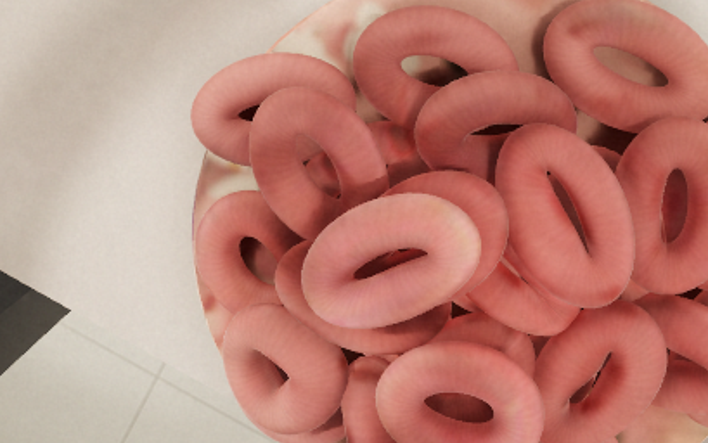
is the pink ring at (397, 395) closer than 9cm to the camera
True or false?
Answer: false
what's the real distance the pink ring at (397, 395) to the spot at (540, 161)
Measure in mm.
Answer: Straight-line distance, the pink ring at (397, 395) to the spot at (540, 161): 42mm.
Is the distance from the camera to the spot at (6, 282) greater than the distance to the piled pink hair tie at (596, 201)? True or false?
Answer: true
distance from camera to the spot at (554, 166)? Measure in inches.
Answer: The spot at (554, 166) sits 5.2in from the camera.
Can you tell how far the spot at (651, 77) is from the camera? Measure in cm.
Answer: The depth of the spot at (651, 77) is 14.1cm.
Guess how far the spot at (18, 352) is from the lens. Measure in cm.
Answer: From the viewpoint of this photo, the spot at (18, 352) is 32.2cm away.
